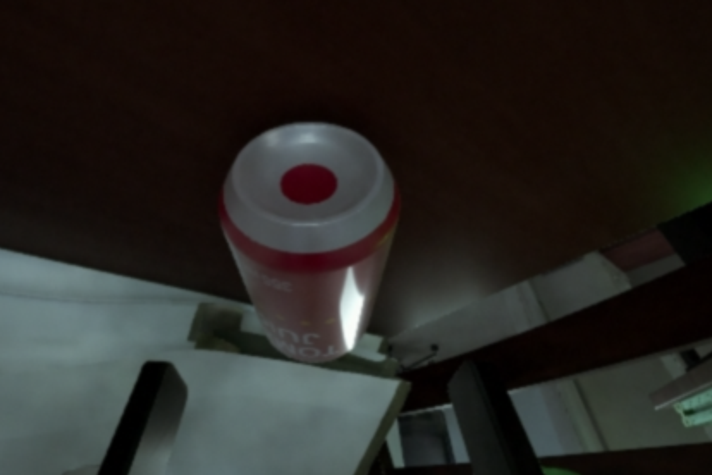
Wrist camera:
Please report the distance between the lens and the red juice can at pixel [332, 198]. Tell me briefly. Approximately 0.110 m.
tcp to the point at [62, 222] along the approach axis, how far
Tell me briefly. It's 0.079 m.
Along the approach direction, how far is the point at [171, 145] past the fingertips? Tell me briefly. The point at [171, 145] is 0.070 m ahead.
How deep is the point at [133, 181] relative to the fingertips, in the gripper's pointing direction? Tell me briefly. Still 0.074 m.
